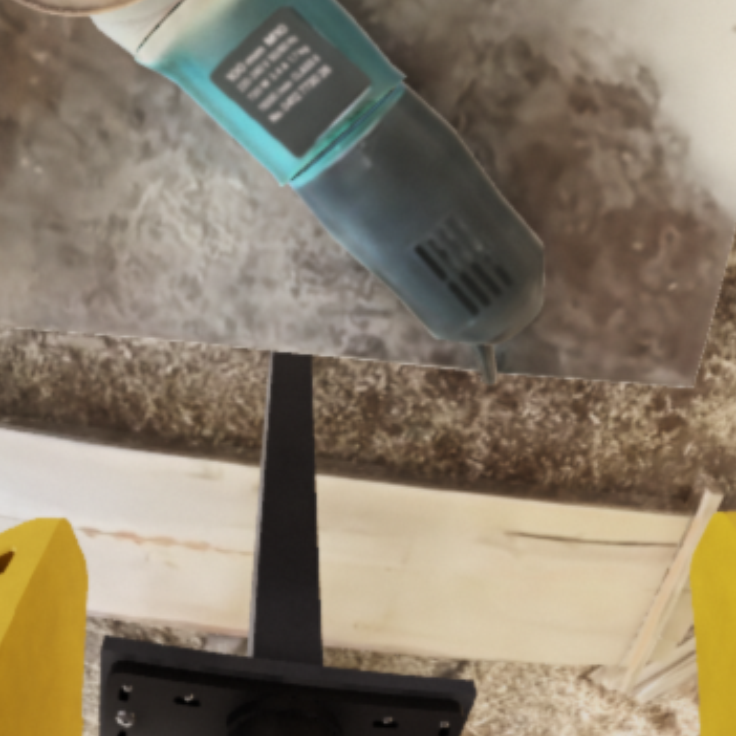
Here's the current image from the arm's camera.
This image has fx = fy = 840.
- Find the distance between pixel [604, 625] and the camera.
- Its depth is about 1.410 metres.
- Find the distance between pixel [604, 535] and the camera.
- Its depth is about 1.325 metres.
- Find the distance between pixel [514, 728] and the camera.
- Its depth is about 1.602 metres.
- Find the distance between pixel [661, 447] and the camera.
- Its depth is about 1.333 metres.
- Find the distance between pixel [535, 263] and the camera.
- Its depth is about 0.315 metres.
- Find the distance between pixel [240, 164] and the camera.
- Its depth is about 0.341 metres.
